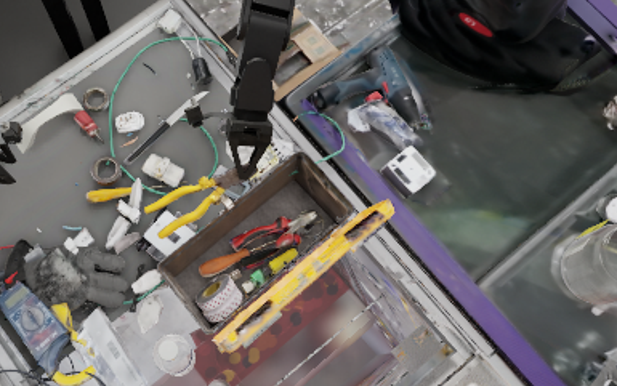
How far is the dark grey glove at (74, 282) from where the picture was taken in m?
~1.24 m
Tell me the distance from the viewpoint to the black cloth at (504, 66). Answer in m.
~1.47 m
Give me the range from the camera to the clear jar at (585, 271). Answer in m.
~1.31 m
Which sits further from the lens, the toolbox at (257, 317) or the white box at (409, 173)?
The white box
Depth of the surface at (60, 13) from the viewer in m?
~1.83 m
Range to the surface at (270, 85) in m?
~1.08 m
